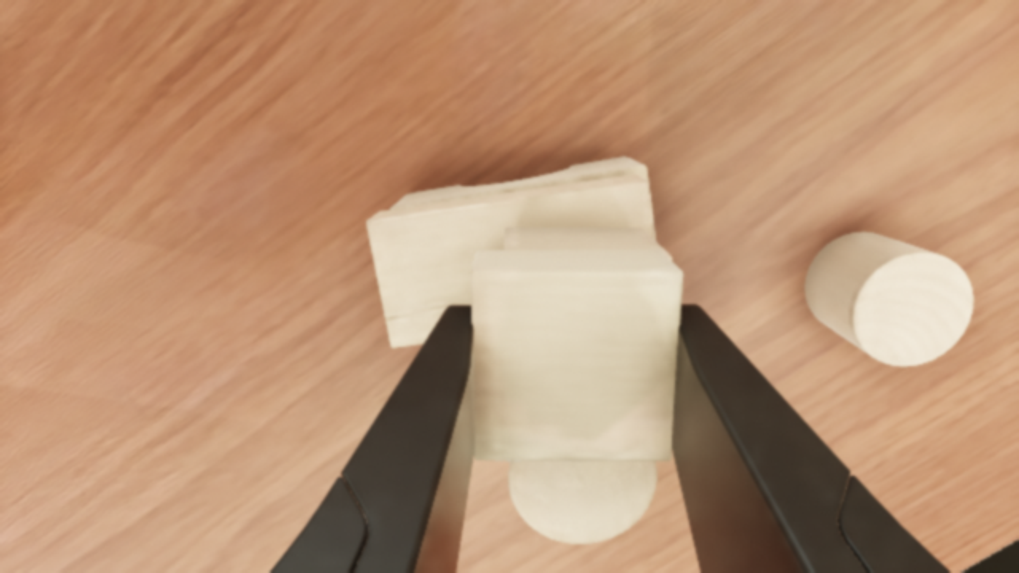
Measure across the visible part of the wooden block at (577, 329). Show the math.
Actual size ≈ 3.1 cm
Edges: (577, 250), (577, 461)
Apparent size = 461 − 250 = 211 px
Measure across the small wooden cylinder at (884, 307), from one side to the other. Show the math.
Actual size ≈ 2.8 cm
Edges: (869, 354), (906, 243)
Apparent size = √((906 − 869)² + (354 − 243)²) = 117 px
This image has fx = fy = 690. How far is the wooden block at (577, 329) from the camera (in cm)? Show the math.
Distance = focal length × actual size ÷ apparent size = 690 × 3.1 ÷ 211 = 10.1 cm
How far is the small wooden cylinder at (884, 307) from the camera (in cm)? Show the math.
Distance = focal length × actual size ÷ apparent size = 690 × 2.8 ÷ 117 = 16.5 cm
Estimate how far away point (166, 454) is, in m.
0.209
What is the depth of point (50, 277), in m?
0.196
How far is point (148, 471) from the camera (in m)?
0.211
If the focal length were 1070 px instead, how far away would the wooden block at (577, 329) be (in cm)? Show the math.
Distance = focal length × actual size ÷ apparent size = 1070 × 3.1 ÷ 211 = 15.7 cm
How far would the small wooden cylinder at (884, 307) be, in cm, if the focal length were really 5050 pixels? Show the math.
Distance = focal length × actual size ÷ apparent size = 5050 × 2.8 ÷ 117 = 120.9 cm
